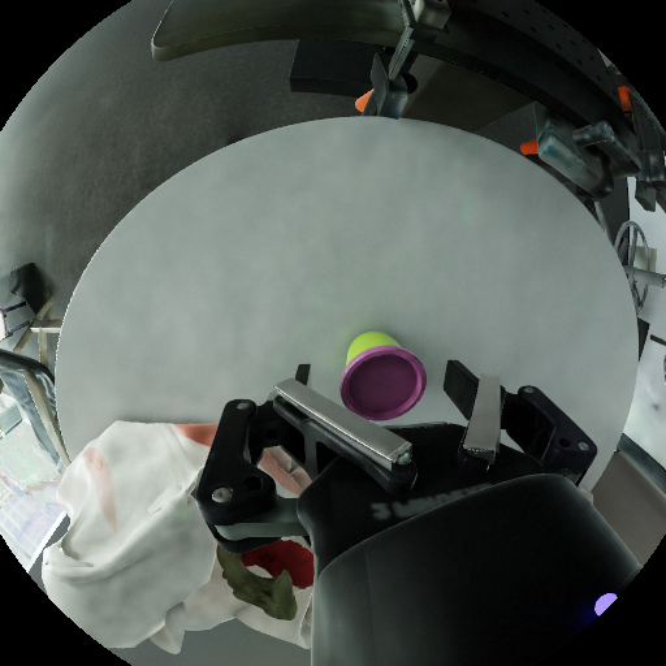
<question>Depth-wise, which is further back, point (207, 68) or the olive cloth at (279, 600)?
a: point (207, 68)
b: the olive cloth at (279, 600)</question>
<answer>a</answer>
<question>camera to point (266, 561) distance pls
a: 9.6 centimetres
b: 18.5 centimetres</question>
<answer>b</answer>
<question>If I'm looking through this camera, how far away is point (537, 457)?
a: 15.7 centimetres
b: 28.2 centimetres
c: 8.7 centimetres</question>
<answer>c</answer>
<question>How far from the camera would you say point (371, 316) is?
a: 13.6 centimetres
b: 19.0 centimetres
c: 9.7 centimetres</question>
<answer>b</answer>
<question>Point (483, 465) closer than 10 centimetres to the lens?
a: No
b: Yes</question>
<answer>b</answer>
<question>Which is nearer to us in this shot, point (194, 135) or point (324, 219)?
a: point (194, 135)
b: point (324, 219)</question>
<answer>b</answer>
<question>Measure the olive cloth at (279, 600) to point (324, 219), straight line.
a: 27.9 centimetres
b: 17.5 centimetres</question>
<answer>a</answer>
